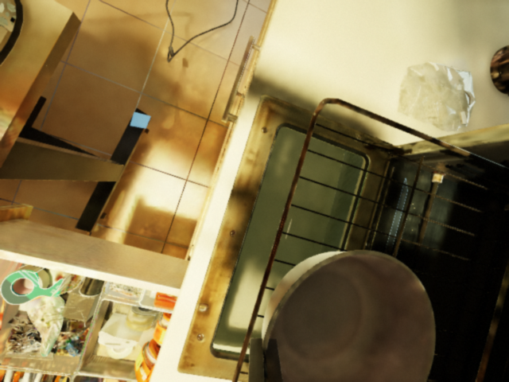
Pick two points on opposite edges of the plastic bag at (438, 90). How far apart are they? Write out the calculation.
Real size ≈ 11.4 cm
Edges: (428, 123), (447, 66)
Size in the image = √((447 - 428)² + (123 - 66)²) = 60 px
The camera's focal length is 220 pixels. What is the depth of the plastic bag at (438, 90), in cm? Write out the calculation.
Distance = focal length · real size / size in the image = 220 · 11.4 / 60 = 41.8 cm
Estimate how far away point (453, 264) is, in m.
0.335
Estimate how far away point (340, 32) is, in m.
0.358
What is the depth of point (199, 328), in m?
0.260
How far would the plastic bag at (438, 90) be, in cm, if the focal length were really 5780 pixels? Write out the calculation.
Distance = focal length · real size / size in the image = 5780 · 11.4 / 60 = 1098.2 cm
